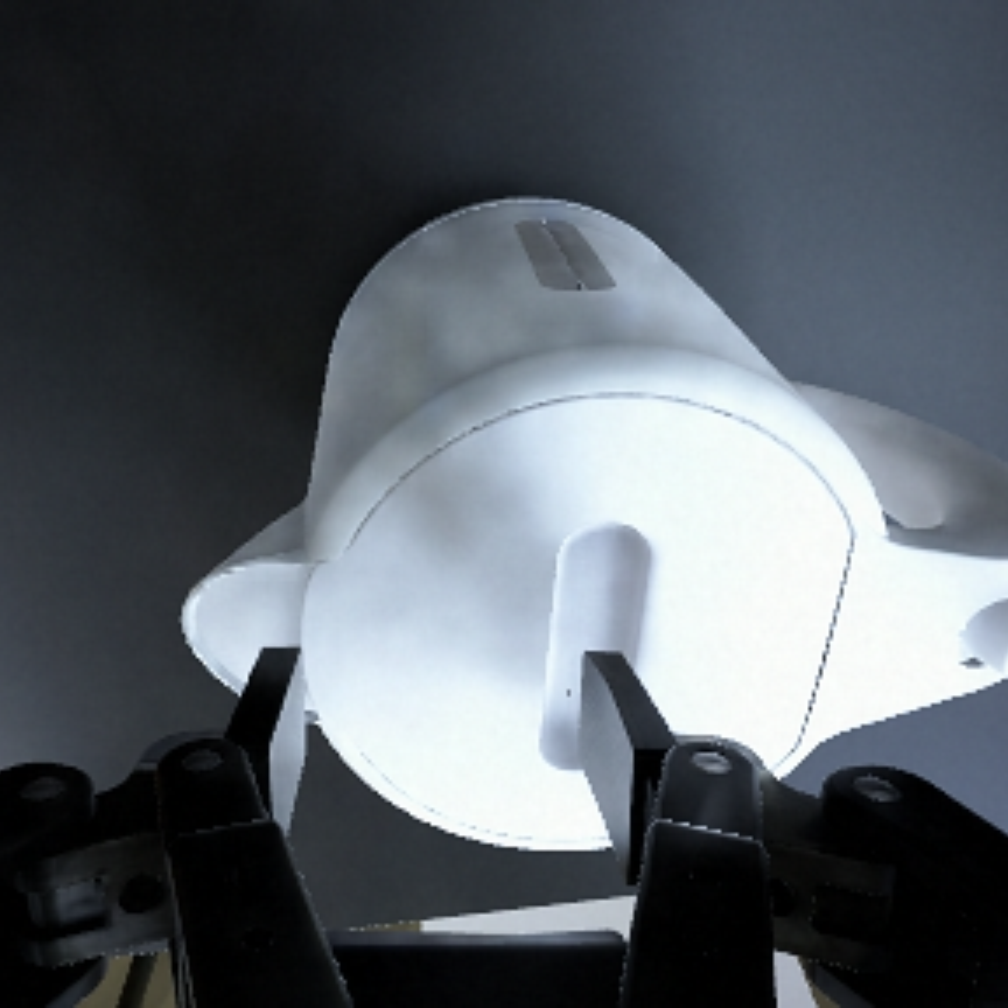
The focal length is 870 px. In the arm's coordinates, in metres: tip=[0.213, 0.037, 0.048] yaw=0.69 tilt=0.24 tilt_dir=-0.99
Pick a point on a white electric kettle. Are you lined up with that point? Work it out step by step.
White electric kettle: pixel (523, 358)
Where the gripper would land: (441, 647)
Error right in the picture ~ 0.013 m
Error up in the picture ~ 0.057 m
Picture right, in the arm's axes = (cos(yaw), sin(yaw)) = (cos(0.69), sin(0.69)) = (0.771, 0.637)
Picture up, in the arm's axes = (-sin(yaw), cos(yaw)) = (-0.637, 0.771)
Move = error right * picture right + error up * picture up = 0.013 * (0.771, 0.637) + 0.057 * (-0.637, 0.771) = (-0.026, 0.052) m
New position = tip + move = (0.213, 0.037) + (-0.026, 0.052) = (0.187, 0.089) m
Length of the move = sqrt((-0.026)**2 + 0.052**2) = 0.058 m
Lined up (within 0.02 m)? 0.058 >= 0.02, so no
